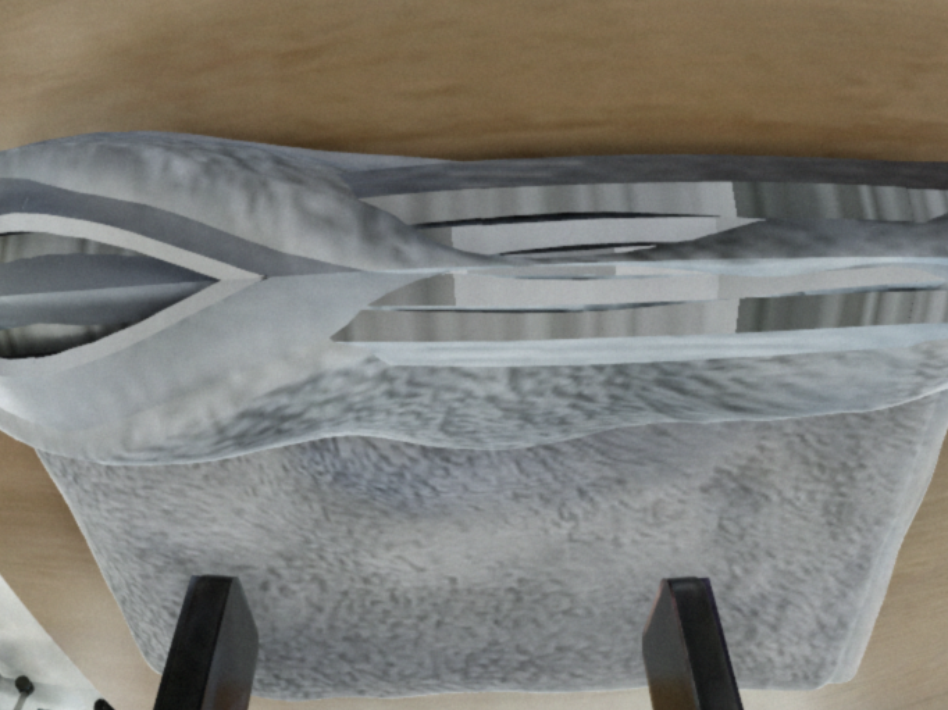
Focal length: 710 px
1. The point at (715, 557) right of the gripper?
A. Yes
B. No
A
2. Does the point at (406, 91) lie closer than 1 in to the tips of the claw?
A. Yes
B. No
B
